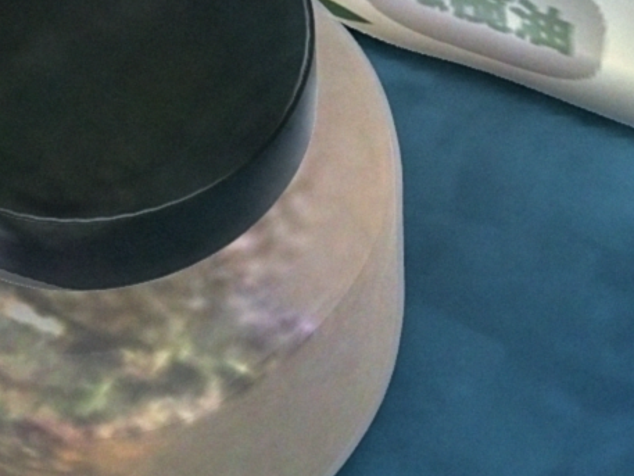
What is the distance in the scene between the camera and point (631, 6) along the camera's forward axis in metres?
0.492

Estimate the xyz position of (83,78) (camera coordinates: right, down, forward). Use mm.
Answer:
(-33, -22, 423)

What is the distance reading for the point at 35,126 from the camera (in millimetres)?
419

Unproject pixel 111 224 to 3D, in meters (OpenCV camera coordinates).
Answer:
(-0.028, -0.002, 0.411)

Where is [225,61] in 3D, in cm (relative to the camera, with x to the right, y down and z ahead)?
(-1.3, -2.5, 42.4)

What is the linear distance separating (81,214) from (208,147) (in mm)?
20

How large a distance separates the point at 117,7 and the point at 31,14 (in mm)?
12

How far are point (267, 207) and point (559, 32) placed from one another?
94mm

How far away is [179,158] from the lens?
41.5 centimetres

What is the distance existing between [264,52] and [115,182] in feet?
0.098

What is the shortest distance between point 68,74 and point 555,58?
0.380 ft

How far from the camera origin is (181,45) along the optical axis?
0.425 m

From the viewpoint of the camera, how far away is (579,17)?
49.9 centimetres

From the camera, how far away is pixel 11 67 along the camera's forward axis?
1.391ft

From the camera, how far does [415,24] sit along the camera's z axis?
0.520m

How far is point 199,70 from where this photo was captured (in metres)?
0.423

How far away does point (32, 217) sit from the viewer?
411mm
